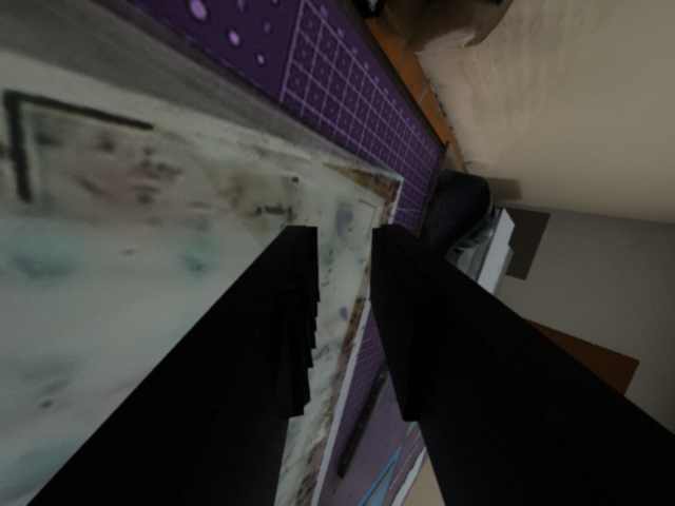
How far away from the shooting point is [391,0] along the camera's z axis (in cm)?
115.1

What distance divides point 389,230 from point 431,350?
0.130 feet

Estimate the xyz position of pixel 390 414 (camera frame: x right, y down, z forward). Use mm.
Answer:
(73, 223, 327)

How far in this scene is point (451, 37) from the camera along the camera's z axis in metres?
1.255

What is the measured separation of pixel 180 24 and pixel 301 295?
0.076 meters

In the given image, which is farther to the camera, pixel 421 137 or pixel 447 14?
pixel 447 14

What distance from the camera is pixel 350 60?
10.5cm

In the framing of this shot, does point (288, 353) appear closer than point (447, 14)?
Yes

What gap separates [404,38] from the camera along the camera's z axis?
1.338m

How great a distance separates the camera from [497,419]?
0.075 feet

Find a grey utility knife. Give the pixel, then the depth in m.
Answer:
[379, 390], 0.236 m

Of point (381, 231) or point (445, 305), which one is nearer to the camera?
point (445, 305)

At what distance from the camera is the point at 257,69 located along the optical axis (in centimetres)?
7.8

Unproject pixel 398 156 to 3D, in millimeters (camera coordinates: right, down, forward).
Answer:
(40, -63, 156)

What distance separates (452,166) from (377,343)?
0.181 m

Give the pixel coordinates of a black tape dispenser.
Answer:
(456,218)

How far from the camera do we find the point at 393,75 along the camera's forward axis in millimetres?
133

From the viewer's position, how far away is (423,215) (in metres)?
0.208
